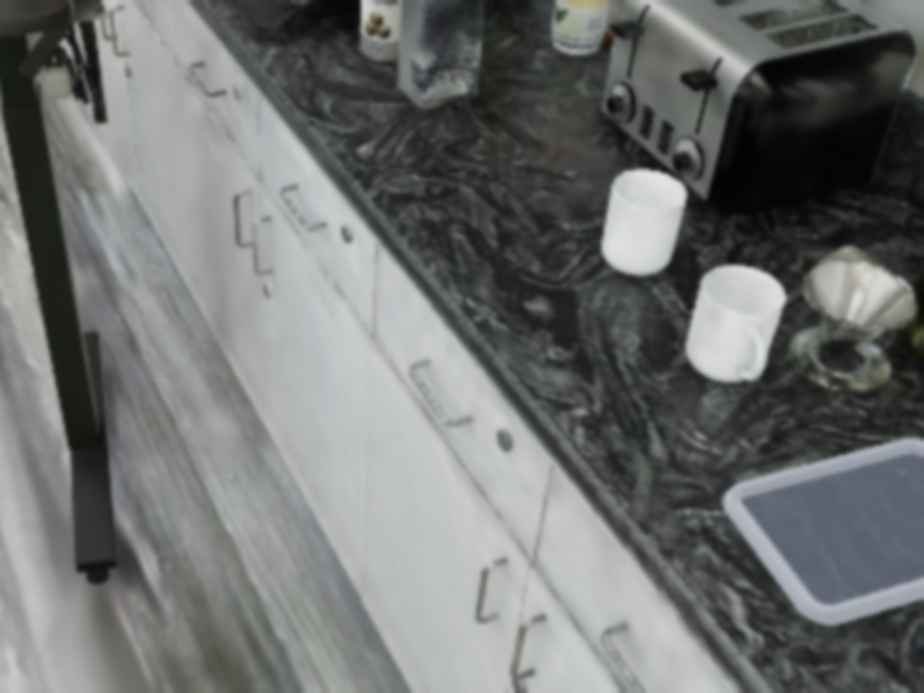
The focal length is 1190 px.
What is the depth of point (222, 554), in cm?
211.9
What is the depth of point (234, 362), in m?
2.298
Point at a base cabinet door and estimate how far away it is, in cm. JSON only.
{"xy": [443, 569], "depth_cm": 151.4}
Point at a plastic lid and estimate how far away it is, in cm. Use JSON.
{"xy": [869, 554], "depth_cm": 100.2}
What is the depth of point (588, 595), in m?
1.168
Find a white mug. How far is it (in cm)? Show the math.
Pixel: (744, 338)
Opposite edges: (721, 379), (749, 267)
Size in the image = sqrt((749 - 721)^2 + (379 - 267)^2) = 115 px
True size ≈ 11.3 cm
Depth = focal length * true size / size in the image = 1190 * 11.3 / 115 = 116.9 cm
